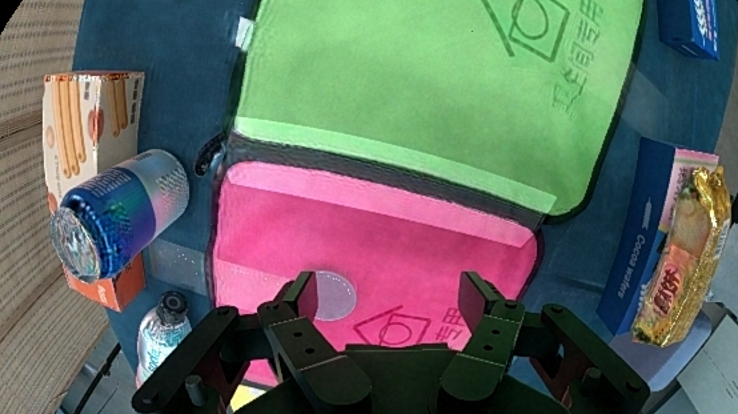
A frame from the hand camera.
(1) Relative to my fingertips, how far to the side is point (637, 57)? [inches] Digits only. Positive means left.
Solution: -8.6
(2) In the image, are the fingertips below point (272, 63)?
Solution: yes
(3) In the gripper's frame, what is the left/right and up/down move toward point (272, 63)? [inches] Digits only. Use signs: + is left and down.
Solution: (3.0, -5.3)
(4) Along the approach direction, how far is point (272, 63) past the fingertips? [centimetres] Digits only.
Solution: 5.6
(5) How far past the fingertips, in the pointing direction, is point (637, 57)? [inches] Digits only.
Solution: 2.0
